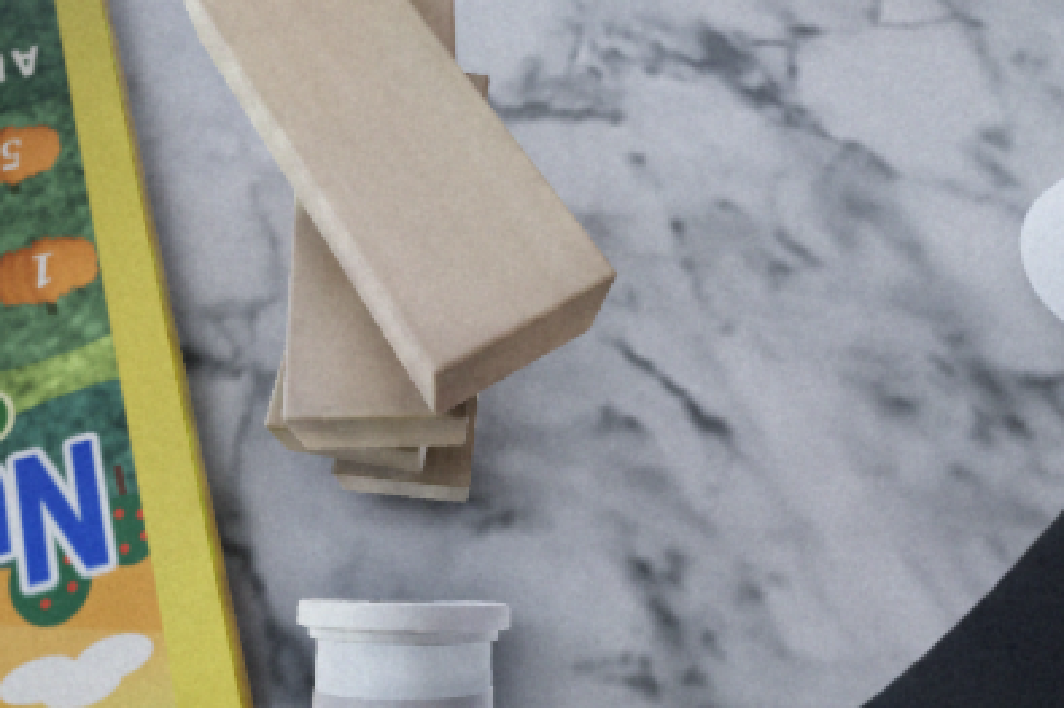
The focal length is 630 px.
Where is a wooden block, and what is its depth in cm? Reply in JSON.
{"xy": [405, 146], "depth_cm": 7.7}
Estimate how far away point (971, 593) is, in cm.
12.1
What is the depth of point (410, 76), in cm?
8.0
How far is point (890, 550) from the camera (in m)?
0.12
